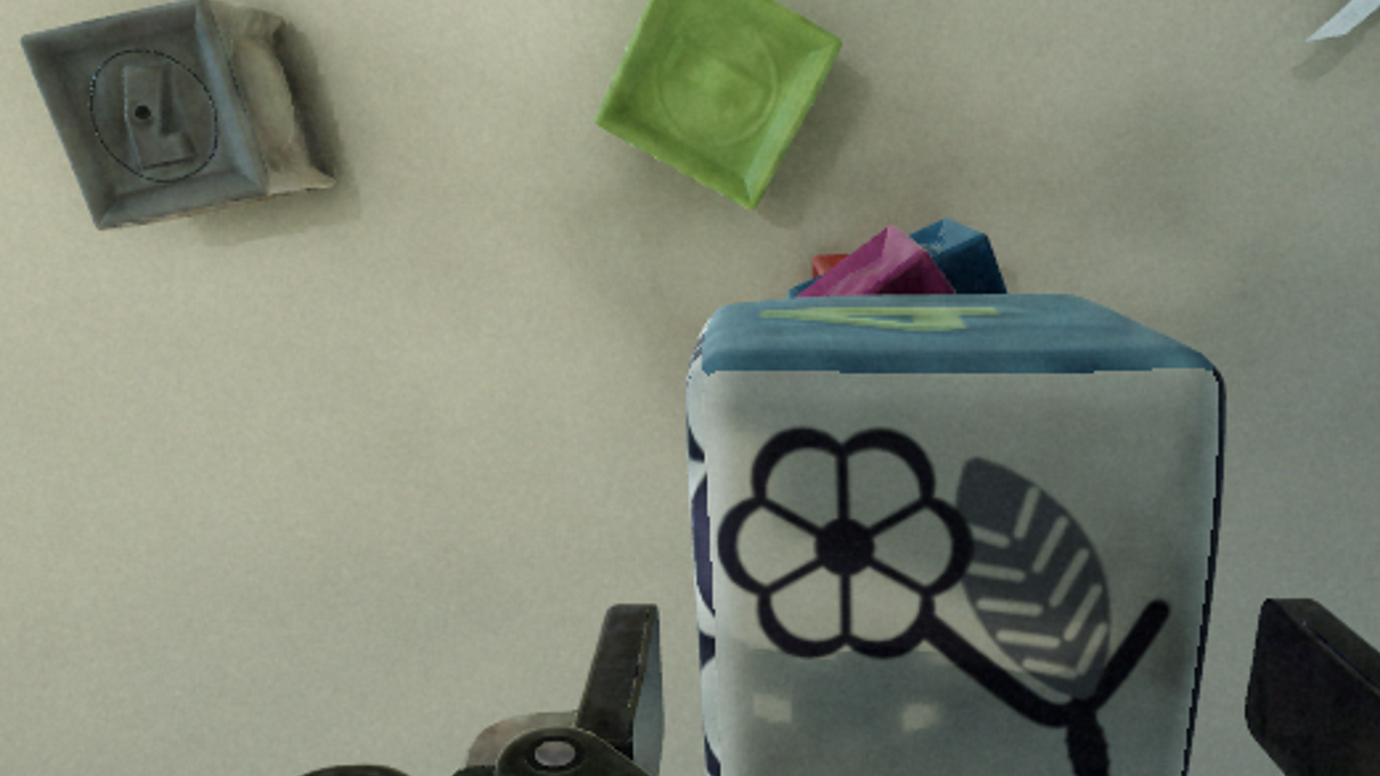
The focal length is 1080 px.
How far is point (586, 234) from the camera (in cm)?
38.0
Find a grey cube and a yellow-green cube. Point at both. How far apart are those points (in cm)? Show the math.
Grey cube: pixel (109, 91), depth: about 31.4 cm
Yellow-green cube: pixel (724, 64), depth: about 31.4 cm
Offset across the image: about 17.8 cm
Depth offset = 31.4 - 31.4 = 0.0 cm
Distance = sqrt(offset across the image^2 + depth offset^2) = sqrt(17.8^2 + 0.0^2) = 17.8 cm
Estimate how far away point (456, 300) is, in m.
0.387
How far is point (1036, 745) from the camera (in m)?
0.171
